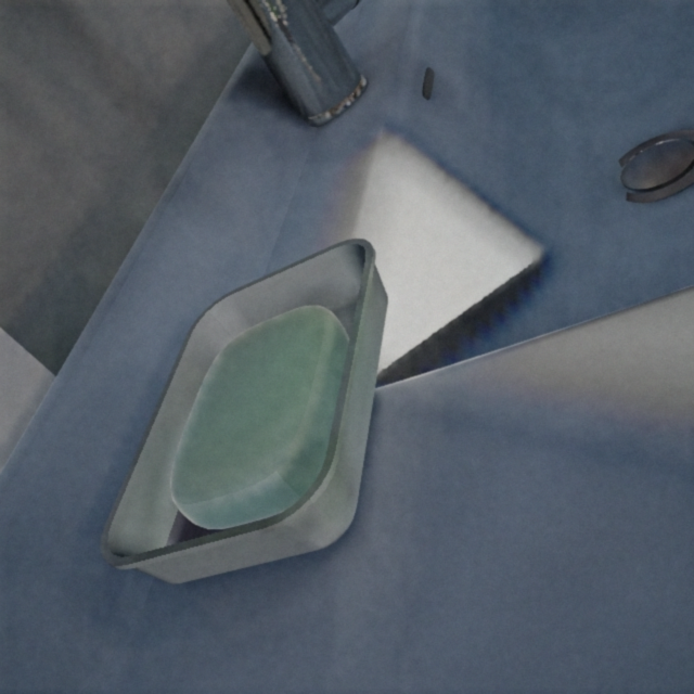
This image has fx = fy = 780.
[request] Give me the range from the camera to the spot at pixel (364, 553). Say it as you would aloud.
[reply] two hundred fourteen millimetres
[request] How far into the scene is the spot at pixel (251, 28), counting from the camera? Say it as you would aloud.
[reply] four hundred fifty-four millimetres
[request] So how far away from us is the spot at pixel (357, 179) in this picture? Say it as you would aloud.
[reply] three hundred ninety-six millimetres
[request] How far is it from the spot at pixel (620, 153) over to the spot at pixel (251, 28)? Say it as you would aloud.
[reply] two hundred fifty-nine millimetres
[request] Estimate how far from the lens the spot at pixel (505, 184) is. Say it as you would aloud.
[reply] four hundred seventy-four millimetres
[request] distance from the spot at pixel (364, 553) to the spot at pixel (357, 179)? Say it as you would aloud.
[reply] two hundred thirty millimetres
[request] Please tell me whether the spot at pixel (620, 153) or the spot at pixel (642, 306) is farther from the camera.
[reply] the spot at pixel (620, 153)
